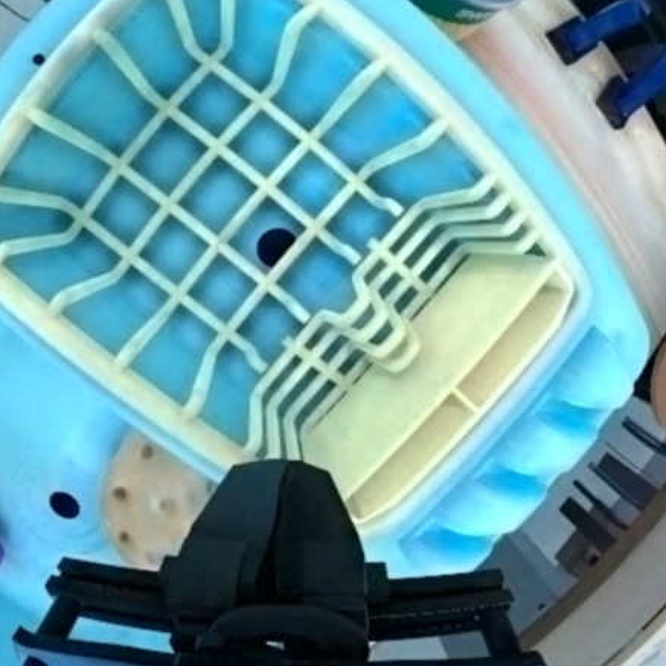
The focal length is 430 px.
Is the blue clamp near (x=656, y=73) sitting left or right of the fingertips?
It's right for the blue clamp near (x=656, y=73).
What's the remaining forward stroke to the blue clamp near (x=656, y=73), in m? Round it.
The blue clamp near (x=656, y=73) is 0.10 metres ahead.
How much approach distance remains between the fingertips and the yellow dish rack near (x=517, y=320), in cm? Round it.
4 centimetres from the fingertips.
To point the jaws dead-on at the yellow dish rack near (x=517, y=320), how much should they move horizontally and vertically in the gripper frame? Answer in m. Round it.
Move the gripper 0.08 metres to the right and 0.04 metres up.
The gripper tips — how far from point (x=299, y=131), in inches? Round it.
My estimate: 5 inches.
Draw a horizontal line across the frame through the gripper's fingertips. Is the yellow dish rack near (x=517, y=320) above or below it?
In the frame, the yellow dish rack near (x=517, y=320) is above the gripper's fingertips.
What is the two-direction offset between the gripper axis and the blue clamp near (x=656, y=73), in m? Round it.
The sideways and vertical offset from the gripper's axis to the blue clamp near (x=656, y=73) is 0.21 metres to the right and 0.19 metres up.
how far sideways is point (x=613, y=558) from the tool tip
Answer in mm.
Maybe 176 millimetres to the right.
